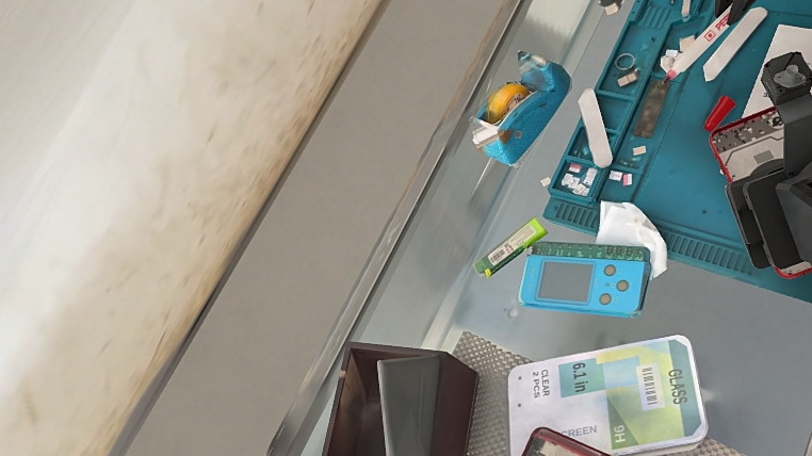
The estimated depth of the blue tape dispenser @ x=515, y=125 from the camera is 31.6 in.
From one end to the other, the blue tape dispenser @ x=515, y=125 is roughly 4.6 in.
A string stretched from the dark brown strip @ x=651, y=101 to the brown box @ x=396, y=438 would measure 16.8 in.
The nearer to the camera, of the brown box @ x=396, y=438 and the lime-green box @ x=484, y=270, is the brown box.
